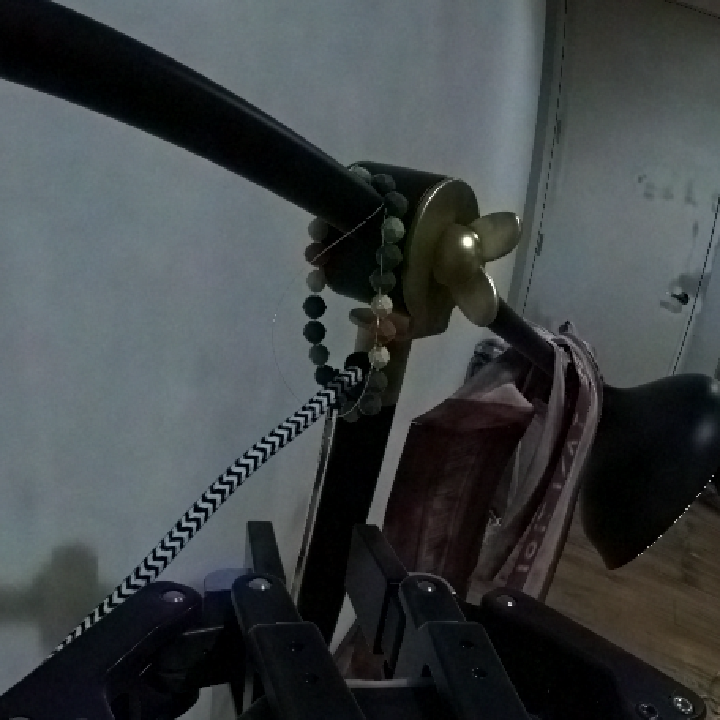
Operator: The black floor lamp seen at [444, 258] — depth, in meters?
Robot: 0.171 m
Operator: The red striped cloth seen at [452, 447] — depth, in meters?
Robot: 0.408 m
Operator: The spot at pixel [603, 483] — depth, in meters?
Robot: 0.473 m
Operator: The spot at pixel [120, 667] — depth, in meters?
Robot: 0.083 m
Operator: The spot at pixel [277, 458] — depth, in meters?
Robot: 0.668 m
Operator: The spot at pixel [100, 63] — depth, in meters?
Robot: 0.083 m
